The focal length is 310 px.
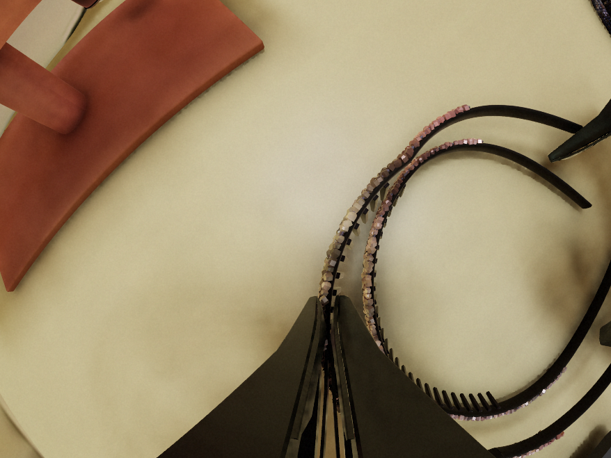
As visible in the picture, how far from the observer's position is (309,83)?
143mm

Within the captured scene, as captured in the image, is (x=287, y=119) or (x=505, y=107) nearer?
(x=505, y=107)

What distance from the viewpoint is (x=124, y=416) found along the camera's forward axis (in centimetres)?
14.1

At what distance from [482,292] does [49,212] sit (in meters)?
0.243

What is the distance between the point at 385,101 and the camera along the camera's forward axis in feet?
0.455

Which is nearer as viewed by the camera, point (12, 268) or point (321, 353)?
point (321, 353)

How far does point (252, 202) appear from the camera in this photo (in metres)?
0.141

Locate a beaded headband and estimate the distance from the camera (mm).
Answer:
(346, 221), 92 mm

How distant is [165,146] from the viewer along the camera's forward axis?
148 mm

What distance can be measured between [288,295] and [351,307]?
54 millimetres

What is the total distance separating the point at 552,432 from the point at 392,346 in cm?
9.2

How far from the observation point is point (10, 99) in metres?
0.097

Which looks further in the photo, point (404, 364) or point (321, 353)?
point (404, 364)

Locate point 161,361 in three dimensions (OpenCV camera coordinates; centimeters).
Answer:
(-7.5, 7.0, 14.1)

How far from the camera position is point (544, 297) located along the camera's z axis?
124 millimetres

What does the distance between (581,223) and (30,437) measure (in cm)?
42.6

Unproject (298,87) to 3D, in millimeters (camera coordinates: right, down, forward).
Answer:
(-3, -70, 143)

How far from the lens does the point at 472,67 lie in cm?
13.5
